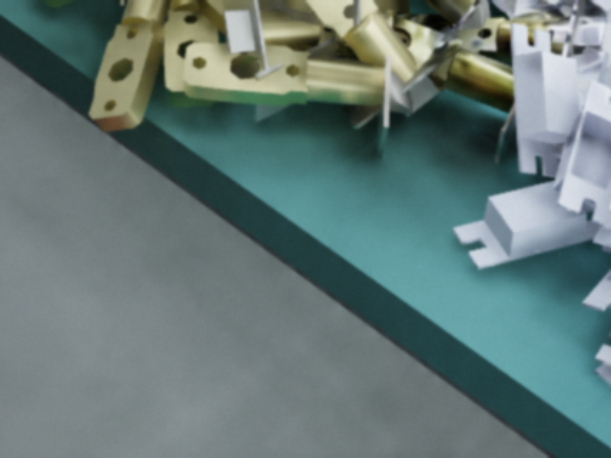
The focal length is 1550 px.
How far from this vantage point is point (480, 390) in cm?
60.5

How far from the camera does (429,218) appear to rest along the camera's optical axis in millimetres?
644

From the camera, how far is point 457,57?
2.183 feet

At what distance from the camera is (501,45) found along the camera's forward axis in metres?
0.683

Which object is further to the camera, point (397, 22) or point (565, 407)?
point (397, 22)

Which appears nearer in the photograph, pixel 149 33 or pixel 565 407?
pixel 565 407

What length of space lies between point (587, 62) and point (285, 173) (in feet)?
0.450

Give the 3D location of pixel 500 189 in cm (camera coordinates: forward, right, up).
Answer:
(65.5, 8.2, 1.7)

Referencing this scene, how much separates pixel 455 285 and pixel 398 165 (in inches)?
2.84

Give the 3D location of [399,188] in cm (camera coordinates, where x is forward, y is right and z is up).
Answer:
(65.6, 4.0, 1.7)

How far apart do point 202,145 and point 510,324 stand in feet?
0.528

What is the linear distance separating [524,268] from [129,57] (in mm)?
200

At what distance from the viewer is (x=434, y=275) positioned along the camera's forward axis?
621 millimetres

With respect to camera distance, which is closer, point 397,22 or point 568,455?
point 568,455

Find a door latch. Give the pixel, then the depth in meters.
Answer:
(199,80), 0.659 meters

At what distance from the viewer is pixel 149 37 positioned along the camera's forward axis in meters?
0.690

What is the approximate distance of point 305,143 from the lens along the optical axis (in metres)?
0.675

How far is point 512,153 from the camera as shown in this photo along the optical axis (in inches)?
26.41
